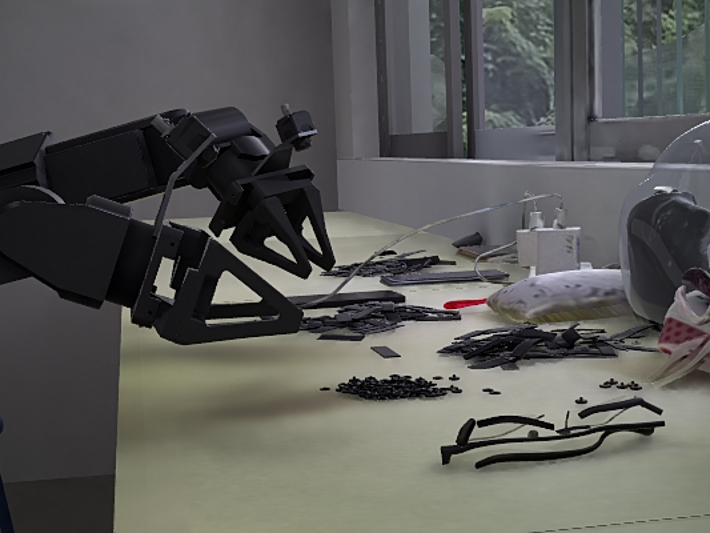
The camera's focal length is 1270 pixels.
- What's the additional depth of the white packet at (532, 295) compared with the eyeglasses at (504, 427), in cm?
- Approximately 52.2 centimetres
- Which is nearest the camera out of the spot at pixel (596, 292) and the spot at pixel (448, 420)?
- The spot at pixel (448, 420)
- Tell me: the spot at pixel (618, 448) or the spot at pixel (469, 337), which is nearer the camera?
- The spot at pixel (618, 448)
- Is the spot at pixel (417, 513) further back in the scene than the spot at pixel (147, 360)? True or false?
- False
